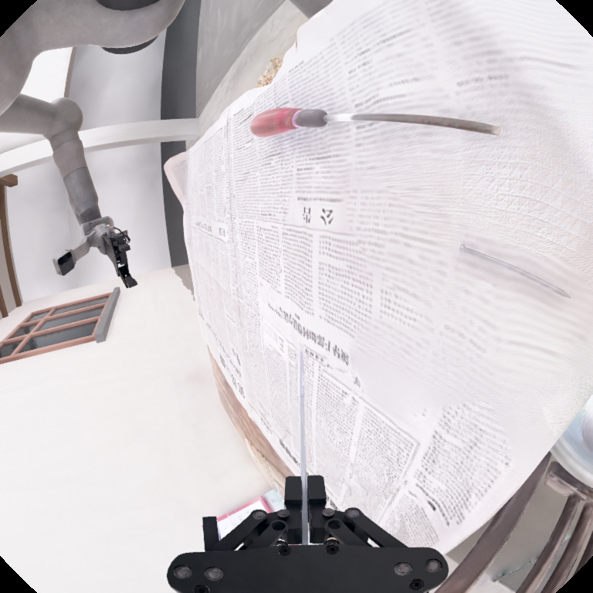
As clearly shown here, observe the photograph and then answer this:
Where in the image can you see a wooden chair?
[552,465]

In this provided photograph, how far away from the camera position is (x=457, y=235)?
10.3 centimetres

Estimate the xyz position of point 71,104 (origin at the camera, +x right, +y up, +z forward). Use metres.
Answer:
(-0.578, 0.492, 0.396)

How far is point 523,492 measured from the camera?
18.1 centimetres

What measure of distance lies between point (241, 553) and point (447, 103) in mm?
192

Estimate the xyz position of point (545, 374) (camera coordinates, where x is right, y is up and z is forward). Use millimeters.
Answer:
(102, -32, 75)

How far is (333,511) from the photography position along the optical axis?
8.7 cm

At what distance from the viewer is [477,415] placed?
0.105m

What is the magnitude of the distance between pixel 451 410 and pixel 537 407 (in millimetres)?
50

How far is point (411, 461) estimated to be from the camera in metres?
0.155

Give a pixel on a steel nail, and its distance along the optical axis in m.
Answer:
[533,277], 0.073 m

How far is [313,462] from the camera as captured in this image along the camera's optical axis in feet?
0.983

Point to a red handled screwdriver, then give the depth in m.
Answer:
(269, 117), 0.171 m

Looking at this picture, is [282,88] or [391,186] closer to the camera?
[391,186]

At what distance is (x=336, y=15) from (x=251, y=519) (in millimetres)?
264

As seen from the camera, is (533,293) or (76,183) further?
(76,183)

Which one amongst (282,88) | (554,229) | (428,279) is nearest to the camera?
(554,229)

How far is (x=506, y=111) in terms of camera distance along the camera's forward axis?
62mm

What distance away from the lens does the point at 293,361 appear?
0.910 feet

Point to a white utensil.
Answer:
(301, 377)

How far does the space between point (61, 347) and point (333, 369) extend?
1921 mm
